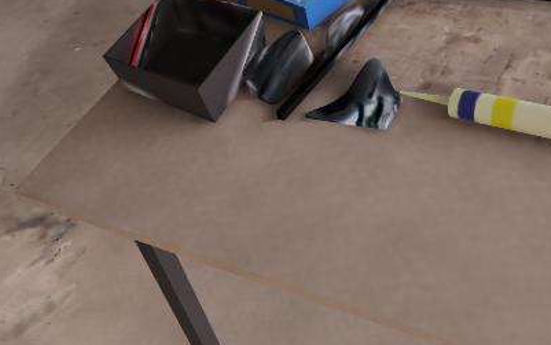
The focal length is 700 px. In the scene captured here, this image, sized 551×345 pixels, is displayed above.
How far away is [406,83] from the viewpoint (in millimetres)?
1206

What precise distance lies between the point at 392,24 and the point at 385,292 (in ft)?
1.98

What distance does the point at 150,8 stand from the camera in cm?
136.3

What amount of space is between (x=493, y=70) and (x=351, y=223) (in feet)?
1.26

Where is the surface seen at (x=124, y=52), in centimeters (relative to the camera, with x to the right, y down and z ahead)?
(-29.3, -23.2, 132.8)

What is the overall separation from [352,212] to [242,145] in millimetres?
250

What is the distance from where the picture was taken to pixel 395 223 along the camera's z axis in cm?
99.9

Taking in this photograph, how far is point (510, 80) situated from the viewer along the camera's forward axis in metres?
1.16

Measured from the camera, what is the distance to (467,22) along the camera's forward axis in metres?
1.29

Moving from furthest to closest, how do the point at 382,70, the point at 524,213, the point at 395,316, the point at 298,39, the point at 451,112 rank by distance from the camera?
the point at 298,39
the point at 382,70
the point at 451,112
the point at 524,213
the point at 395,316

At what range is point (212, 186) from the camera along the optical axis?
3.700ft

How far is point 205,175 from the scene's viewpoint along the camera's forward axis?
114.9cm

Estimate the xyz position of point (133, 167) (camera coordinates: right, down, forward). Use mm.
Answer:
(-247, -10, 1202)

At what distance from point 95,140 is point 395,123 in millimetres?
544

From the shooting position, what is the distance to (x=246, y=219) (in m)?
1.06

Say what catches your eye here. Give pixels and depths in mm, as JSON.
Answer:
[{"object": "dark gray crate", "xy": [197, 46], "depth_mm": 1423}]

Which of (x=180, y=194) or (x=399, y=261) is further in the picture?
(x=180, y=194)

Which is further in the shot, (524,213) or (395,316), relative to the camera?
(524,213)
